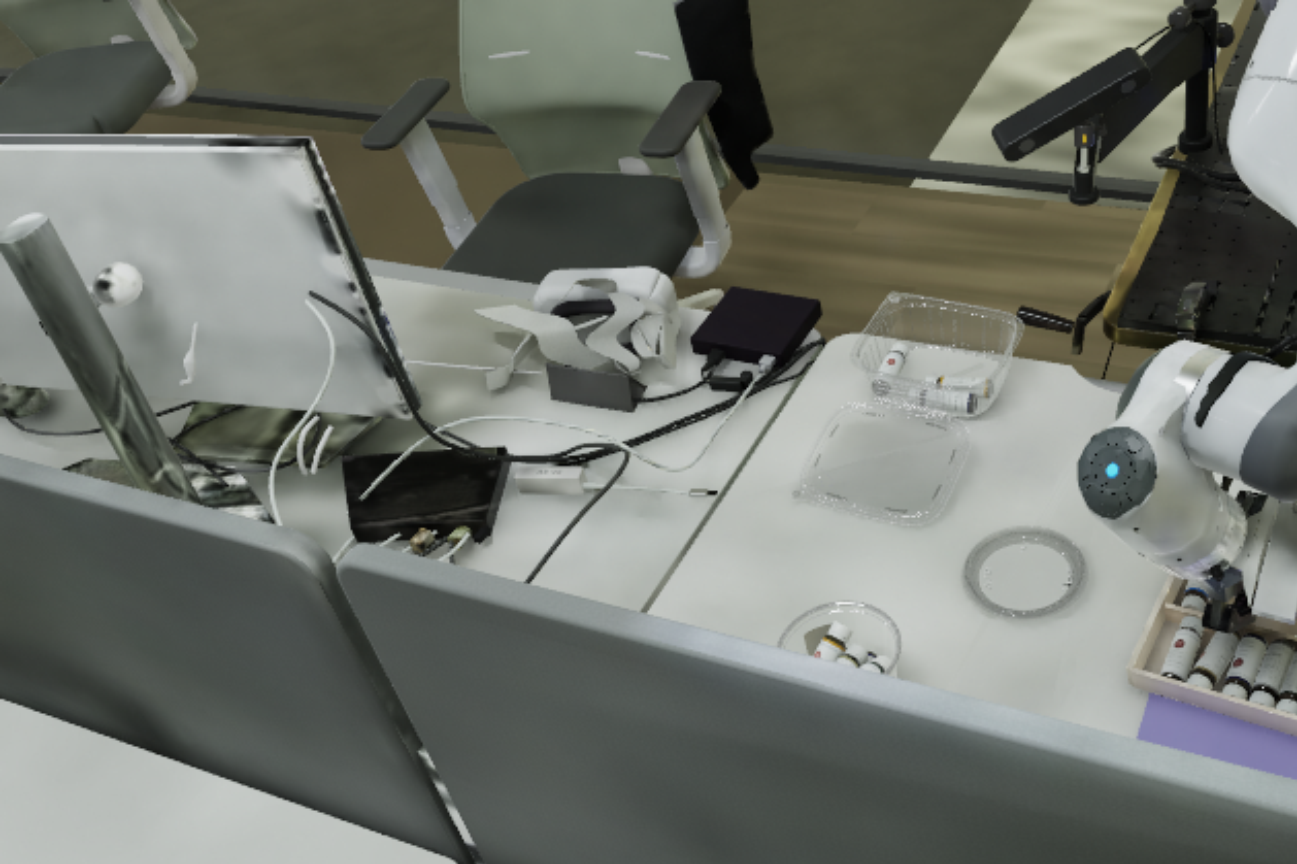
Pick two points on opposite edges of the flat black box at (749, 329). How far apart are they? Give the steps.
True size ≈ 14.6 cm
Edge pixels: (695, 329), (810, 329)
Apparent size = 810 - 695 = 115 px
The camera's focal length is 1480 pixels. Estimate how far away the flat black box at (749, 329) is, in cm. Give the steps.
Depth = focal length · true size / apparent size = 1480 · 14.6 / 115 = 187.9 cm
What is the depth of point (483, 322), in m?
2.016
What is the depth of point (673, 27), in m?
2.595
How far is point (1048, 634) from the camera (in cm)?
145.0
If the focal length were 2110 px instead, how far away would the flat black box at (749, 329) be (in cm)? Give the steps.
Depth = focal length · true size / apparent size = 2110 · 14.6 / 115 = 267.9 cm
